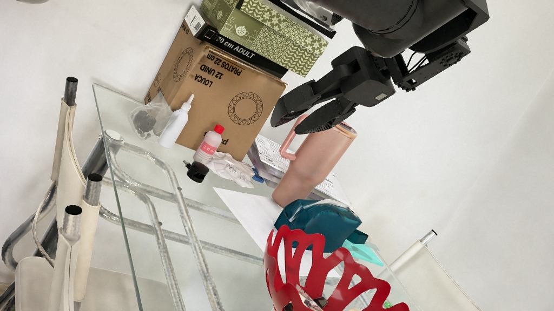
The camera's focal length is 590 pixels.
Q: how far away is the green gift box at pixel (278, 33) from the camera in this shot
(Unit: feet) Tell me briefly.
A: About 4.7 feet from the camera.
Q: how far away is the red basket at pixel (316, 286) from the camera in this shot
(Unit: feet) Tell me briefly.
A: About 3.7 feet from the camera.
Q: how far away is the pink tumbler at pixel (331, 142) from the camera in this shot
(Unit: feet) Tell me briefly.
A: About 4.7 feet from the camera.
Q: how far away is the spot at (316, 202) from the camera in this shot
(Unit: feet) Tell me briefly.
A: About 4.4 feet from the camera.
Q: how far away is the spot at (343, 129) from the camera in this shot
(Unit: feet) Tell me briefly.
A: About 4.7 feet from the camera.
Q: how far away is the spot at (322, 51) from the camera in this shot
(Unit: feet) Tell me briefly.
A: About 4.9 feet from the camera.
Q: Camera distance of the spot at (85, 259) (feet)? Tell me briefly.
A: 3.0 feet, roughly.
